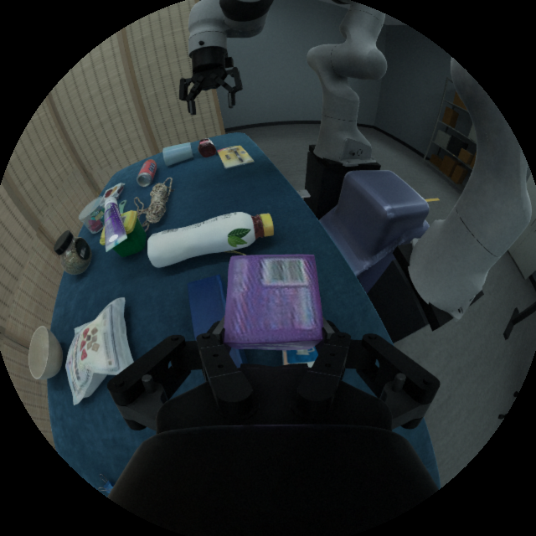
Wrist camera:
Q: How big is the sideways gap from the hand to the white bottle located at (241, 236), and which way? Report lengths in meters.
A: 0.049 left
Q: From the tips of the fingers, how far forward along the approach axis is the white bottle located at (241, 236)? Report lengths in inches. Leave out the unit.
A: 6.3
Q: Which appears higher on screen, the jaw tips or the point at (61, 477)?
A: the jaw tips
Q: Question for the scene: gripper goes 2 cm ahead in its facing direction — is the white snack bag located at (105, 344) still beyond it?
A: yes
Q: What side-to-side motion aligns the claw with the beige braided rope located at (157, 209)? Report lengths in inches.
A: 10.5 left
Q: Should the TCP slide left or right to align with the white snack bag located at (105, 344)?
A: left
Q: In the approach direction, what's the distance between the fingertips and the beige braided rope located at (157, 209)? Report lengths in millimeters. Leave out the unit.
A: 248
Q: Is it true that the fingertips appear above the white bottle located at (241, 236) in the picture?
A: no
